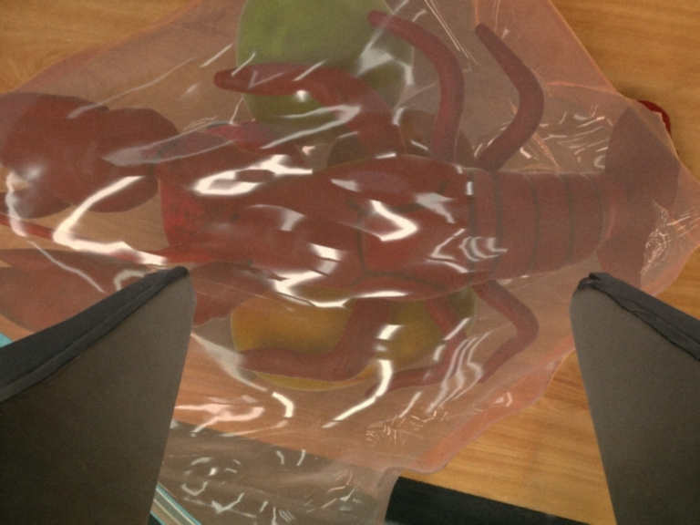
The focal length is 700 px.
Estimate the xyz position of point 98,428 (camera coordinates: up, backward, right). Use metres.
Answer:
(-0.025, -0.105, -0.038)

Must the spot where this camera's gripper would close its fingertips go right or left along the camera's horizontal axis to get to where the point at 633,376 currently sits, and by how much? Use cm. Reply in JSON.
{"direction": "right", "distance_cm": 4.2}

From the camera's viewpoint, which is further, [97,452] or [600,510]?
[600,510]

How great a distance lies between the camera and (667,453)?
10.3 centimetres

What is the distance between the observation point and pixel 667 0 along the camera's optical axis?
11.83 inches

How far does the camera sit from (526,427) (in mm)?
339

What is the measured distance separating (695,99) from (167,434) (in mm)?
273

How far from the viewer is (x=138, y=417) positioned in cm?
12.1

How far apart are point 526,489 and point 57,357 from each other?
0.297 m

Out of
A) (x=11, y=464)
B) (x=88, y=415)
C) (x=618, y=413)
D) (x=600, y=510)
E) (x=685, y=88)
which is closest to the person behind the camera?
(x=11, y=464)

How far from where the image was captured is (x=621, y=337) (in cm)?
12.1

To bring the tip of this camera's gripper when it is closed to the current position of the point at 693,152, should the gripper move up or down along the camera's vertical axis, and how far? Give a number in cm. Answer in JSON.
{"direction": "up", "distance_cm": 5.0}

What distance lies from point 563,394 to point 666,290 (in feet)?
0.222

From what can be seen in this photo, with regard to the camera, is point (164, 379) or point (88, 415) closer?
point (88, 415)

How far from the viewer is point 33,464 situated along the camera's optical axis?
85mm

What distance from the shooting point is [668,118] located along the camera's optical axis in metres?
0.282

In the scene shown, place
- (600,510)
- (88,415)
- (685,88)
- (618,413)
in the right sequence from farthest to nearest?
(600,510), (685,88), (618,413), (88,415)

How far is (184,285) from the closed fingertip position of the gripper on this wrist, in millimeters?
40

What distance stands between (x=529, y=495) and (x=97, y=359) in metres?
0.291

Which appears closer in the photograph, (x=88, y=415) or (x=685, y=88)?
(x=88, y=415)

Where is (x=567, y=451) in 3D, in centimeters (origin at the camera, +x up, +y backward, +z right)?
(-9.2, -33.8, 10.6)

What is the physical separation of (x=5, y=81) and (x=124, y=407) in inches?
11.71

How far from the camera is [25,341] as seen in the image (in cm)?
10.1

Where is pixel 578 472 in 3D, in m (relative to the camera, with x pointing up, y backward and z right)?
(-0.102, -0.339, 0.111)

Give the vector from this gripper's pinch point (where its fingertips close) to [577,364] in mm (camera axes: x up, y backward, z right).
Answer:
(-47, -187, 103)

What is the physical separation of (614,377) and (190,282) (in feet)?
0.286

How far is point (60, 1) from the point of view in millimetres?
341
